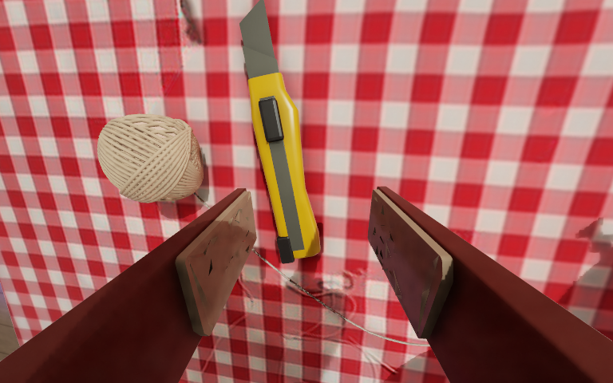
Question: To aim at pixel (102, 136), where should the TCP go, across and up or down? Tell me briefly.
Answer: Just 10 centimetres left and 3 centimetres up.

Question: Is the pointing axis of your fingers within 5 centimetres of pixel (117, 136)? Return a boolean.
Answer: false

Question: lateral offset of the yellow utility cutter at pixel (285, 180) from the end effector's fingertips. Tell me briefly.
Answer: Approximately 2 centimetres left.

Question: How far away along the pointing direction is the beige string spool @ (172, 166) from the gripper fingertips? Tell me briefly.
Answer: Around 3 centimetres to go.

Question: The beige string spool @ (172, 166) sits on which side of the fingers, left or right? Tell me briefly.
Answer: Easy: left.

Question: 8 centimetres forward along the gripper axis — would that still leave it short of the yellow utility cutter? Return a boolean.
Answer: false

Question: How far off is pixel (104, 150) from the hand's fingertips? Tell me briefly.
Answer: 11 centimetres.

Question: How far forward, along the gripper's axis, is pixel (117, 136) from the tips of the jaws? Tell me briefly.
Answer: 3 centimetres from the fingertips.

